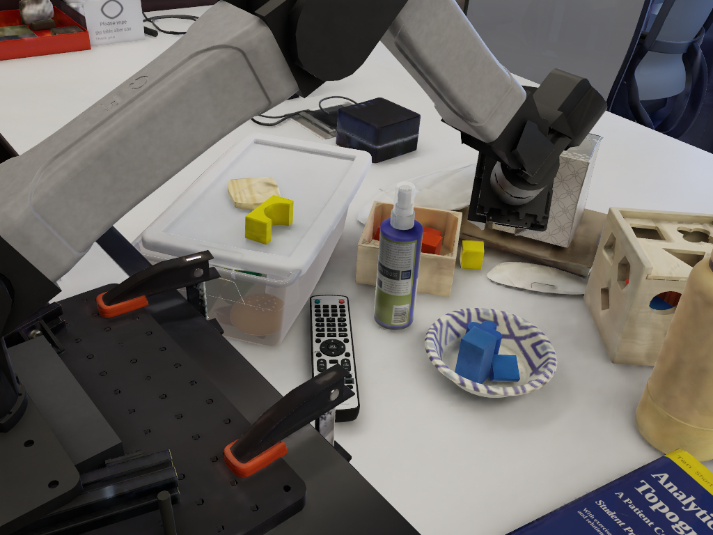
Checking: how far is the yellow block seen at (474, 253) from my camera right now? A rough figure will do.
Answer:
97 cm
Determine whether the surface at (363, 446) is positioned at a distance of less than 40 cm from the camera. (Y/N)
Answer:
N
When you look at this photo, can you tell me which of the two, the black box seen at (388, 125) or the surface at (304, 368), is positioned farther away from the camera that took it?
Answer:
The black box seen at (388, 125)
